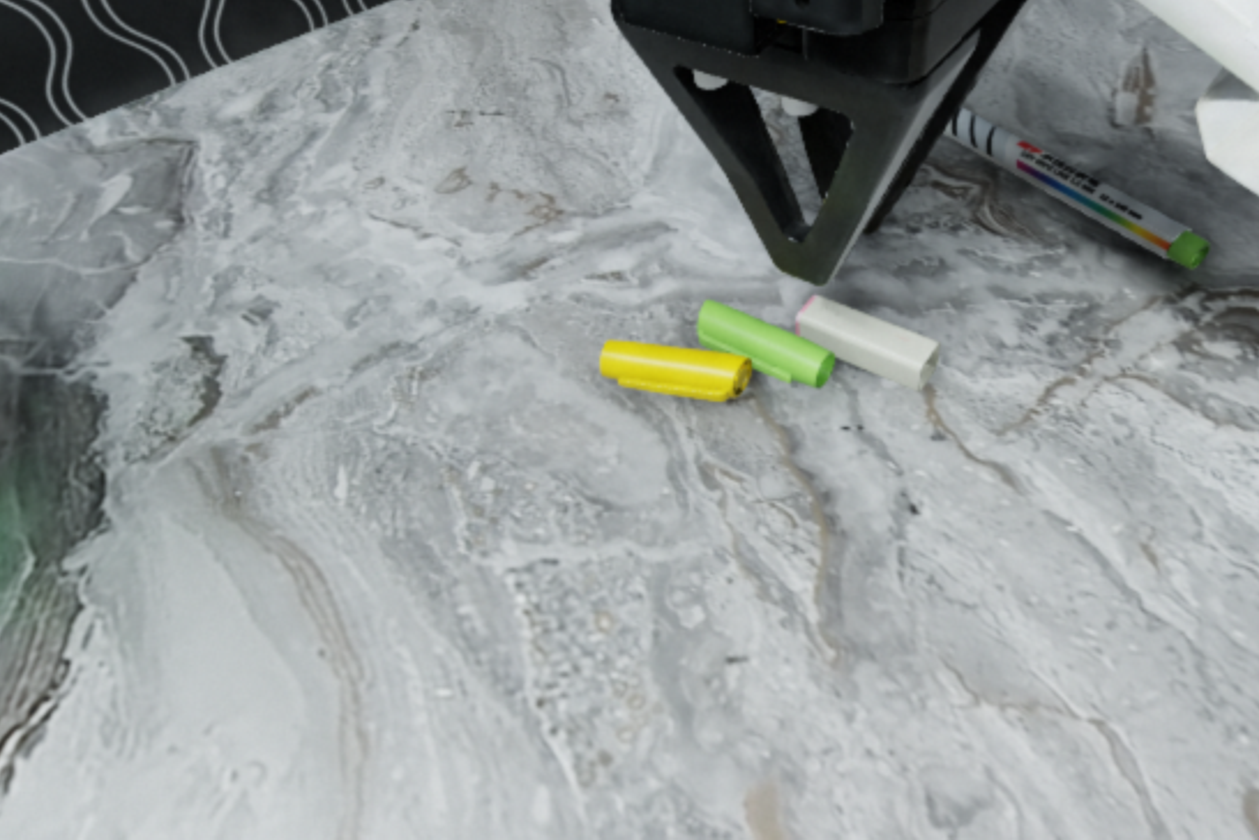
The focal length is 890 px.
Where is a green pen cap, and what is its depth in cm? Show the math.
Position in the image: (775, 345)
Endpoints: (698, 319), (829, 375)
Apparent span = sqrt((829 - 698)^2 + (375 - 319)^2) = 142 px
Physical span ≈ 4.0 cm
Distance = focal length * physical span / apparent span = 890 * 4.0 / 142 = 25.1 cm
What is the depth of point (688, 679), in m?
0.198
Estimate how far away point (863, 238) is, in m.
0.284
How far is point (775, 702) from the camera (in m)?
0.192
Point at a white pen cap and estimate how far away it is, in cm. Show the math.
Position in the image: (849, 333)
Endpoints: (798, 314), (935, 369)
Apparent span = sqrt((935 - 798)^2 + (369 - 314)^2) = 148 px
Physical span ≈ 4.0 cm
Distance = focal length * physical span / apparent span = 890 * 4.0 / 148 = 24.1 cm
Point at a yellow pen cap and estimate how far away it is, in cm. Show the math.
Position in the image: (660, 377)
Endpoints: (600, 361), (749, 380)
Apparent span = sqrt((749 - 600)^2 + (380 - 361)^2) = 150 px
Physical span ≈ 4.2 cm
Distance = focal length * physical span / apparent span = 890 * 4.2 / 150 = 24.9 cm
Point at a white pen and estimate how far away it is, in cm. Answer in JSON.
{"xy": [1082, 185], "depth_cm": 27.0}
